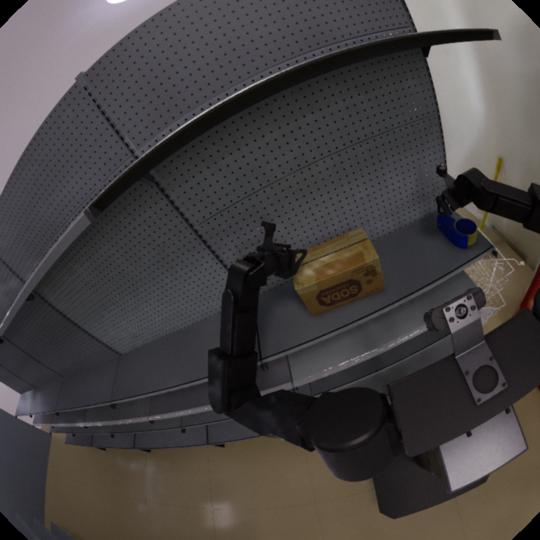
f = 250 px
I need the actual distance from the brown cardboard box at <356, 261> to the blue tape dispenser at <464, 237>, not the on-screen one. Report lengths in mm.
Approximately 398 millimeters

camera to the blue tape dispenser at <464, 237> distance pls
Report lengths in mm.
Approximately 633 millimeters

Looking at this photo, would you say the white wire basket at <520, 263> is nearer to the camera than point <463, 187>? Answer yes or no.
No

Is point <498, 345> or the brown cardboard box at <356, 261> the nearer one?
Point <498, 345>

Check: point <212, 393> nearer than 800 millimeters to camera? Answer yes or no.
Yes

how far away is point <478, 411> from the camera in this shot
Report lengths in mm.
Approximately 197 millimeters

closer to camera: point <461, 408> or point <226, 391>?
Point <461, 408>

Let me check the distance from the white wire basket at <520, 263> to point <500, 424>. Report lengths in mm.
Approximately 1081 millimeters

